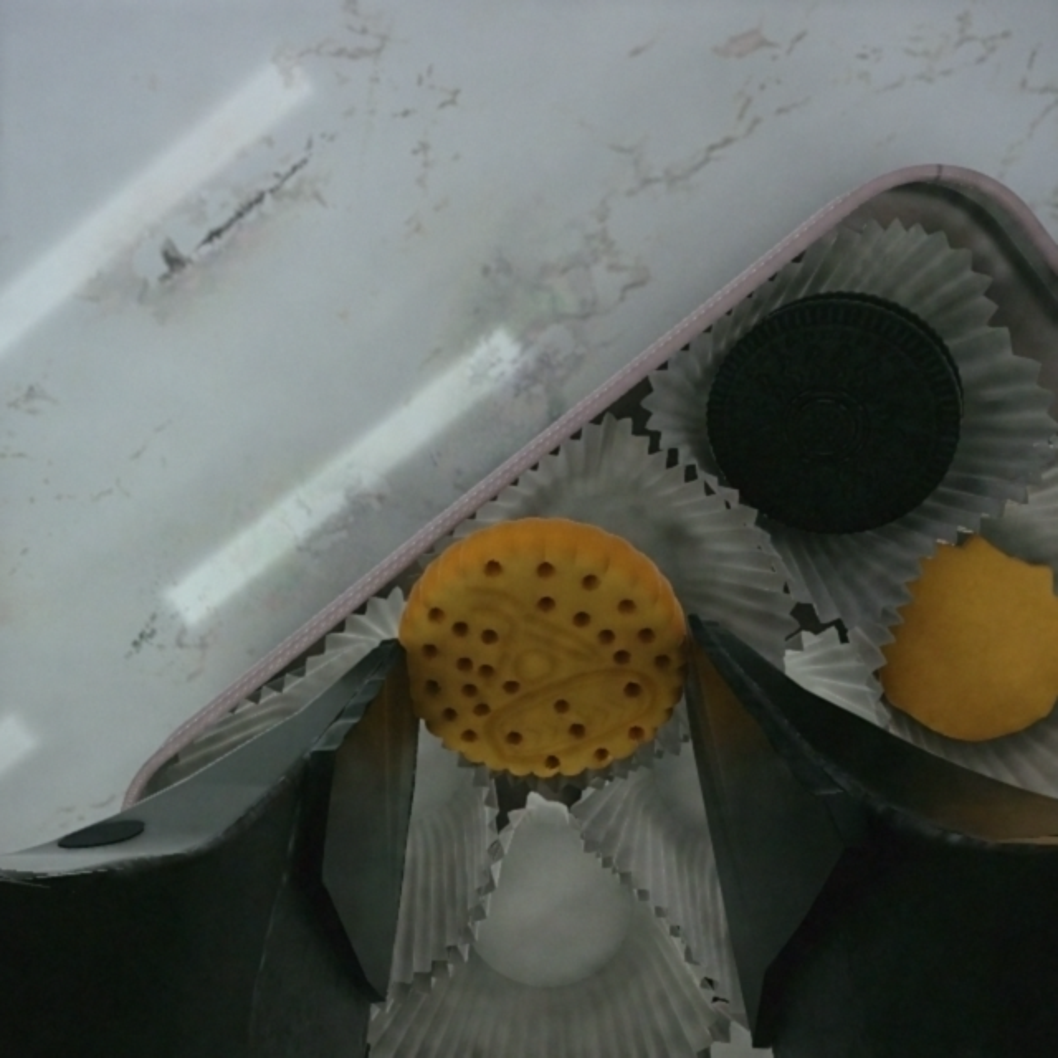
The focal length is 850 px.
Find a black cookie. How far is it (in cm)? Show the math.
Location: (872, 417)
Edges: (748, 504), (928, 324)
Span in the image = sqrt((928 - 748)**2 + (504 - 324)**2) = 255 px
True span ~ 4.7 cm
Distance from the camera = focal length * true span / span in the image = 850 * 4.7 / 255 = 15.7 cm
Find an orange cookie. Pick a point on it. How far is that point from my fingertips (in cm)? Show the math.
Where the fingertips would meet: pixel (540, 621), depth ~ 14.1 cm
Orange cookie: pixel (546, 632), depth ~ 13.3 cm
Ahead = object depth - fingertip depth = 13.3 - 14.1 = -0.8 cm
Right of the fingertips ~ 0.1 cm
Down from the fingertips ~ 0.1 cm
Straight-line distance = sqrt(ahead**2 + right**2 + down**2) = sqrt((-0.8)**2 + 0.1**2 + 0.1**2) = 0.8 cm
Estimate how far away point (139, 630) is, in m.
0.201
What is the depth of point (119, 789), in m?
0.205
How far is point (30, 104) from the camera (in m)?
0.191
